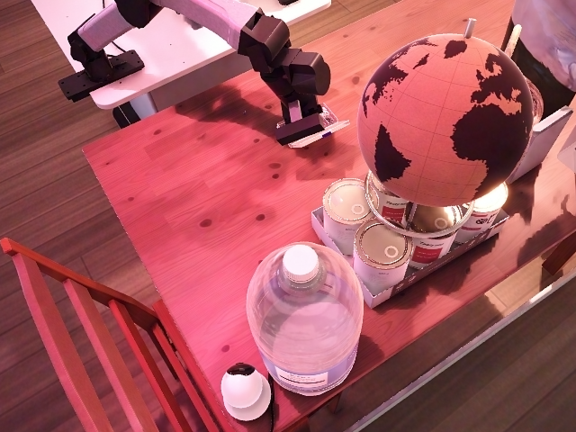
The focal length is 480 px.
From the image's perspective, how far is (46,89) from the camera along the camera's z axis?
7.575ft

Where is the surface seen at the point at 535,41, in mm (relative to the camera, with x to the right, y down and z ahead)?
(508, -356, 969)

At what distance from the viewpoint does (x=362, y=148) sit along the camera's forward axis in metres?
0.691

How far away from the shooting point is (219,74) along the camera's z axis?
1461 mm

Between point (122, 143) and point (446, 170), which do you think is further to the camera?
point (122, 143)

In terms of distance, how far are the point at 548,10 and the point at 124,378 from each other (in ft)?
3.455

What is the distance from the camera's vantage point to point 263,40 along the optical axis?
2.622 ft

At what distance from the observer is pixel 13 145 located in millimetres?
2133

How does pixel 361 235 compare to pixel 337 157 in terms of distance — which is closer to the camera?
pixel 361 235

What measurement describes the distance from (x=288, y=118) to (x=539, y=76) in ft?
1.731

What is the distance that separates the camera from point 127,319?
1022mm

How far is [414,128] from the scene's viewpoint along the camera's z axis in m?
0.596

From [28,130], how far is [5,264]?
2.191 feet

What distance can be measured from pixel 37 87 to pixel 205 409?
74.72 inches

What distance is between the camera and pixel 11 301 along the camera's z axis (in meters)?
1.735

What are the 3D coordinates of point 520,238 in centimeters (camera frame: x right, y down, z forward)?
(44.5, 4.2, 90.6)

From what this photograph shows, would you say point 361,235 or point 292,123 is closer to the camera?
point 361,235
